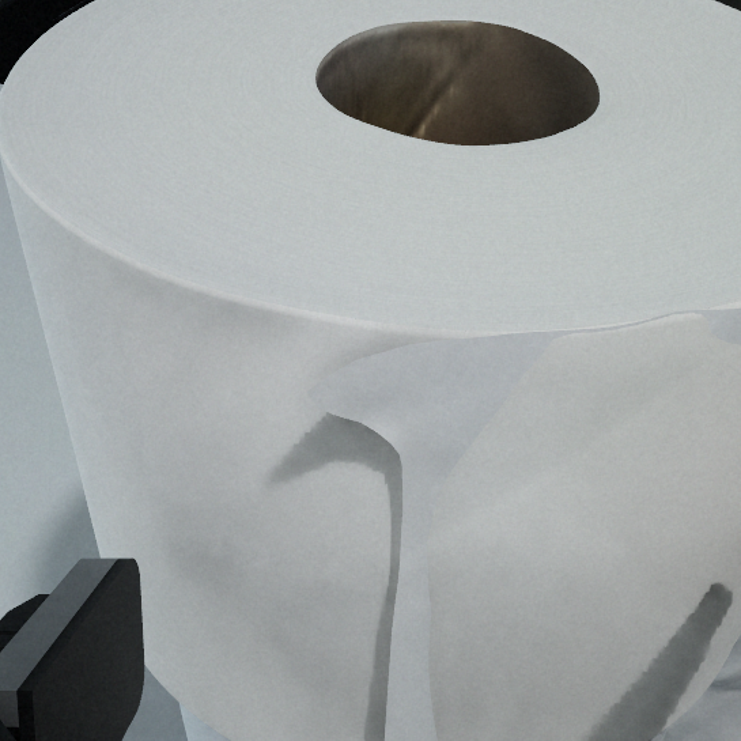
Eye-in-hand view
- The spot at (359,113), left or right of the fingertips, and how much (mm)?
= 16 to the left
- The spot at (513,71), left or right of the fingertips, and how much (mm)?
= 12 to the right
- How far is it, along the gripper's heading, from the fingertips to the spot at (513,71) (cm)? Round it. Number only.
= 5
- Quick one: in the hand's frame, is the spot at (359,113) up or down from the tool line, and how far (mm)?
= 71 up
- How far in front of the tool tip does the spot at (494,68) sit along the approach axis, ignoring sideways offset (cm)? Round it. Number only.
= 5
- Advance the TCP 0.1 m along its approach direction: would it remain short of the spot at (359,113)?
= no
